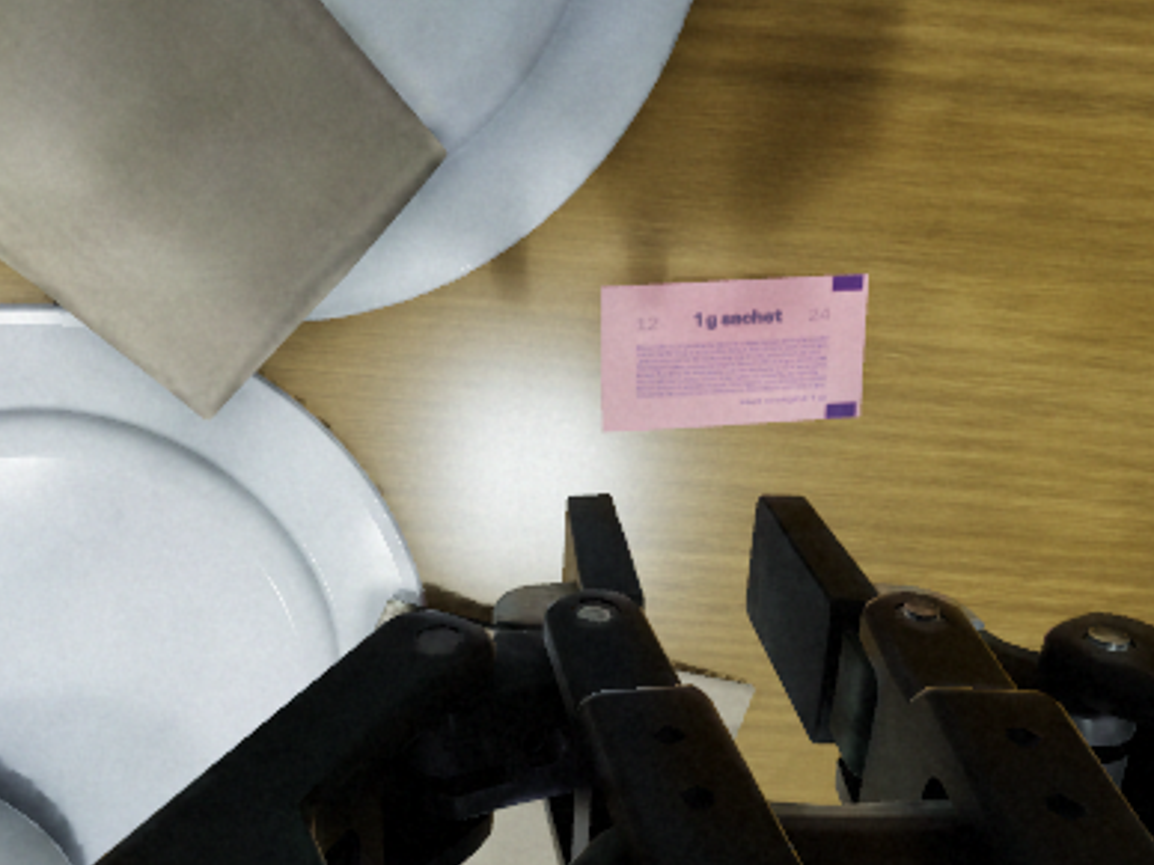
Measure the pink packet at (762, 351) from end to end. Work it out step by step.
True size ≈ 6.1 cm
Endpoints: (600, 359), (862, 347)
Size in the image = √((862 - 600)² + (359 - 347)²) = 262 px
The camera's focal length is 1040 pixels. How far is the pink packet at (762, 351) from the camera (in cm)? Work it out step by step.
Distance from the camera = focal length × true size / size in the image = 1040 × 6.1 / 262 = 24.2 cm
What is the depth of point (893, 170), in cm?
23.0
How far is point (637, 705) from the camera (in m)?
0.10
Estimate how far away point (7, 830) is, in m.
0.27
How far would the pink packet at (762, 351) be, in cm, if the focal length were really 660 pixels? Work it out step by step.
Distance from the camera = focal length × true size / size in the image = 660 × 6.1 / 262 = 15.4 cm
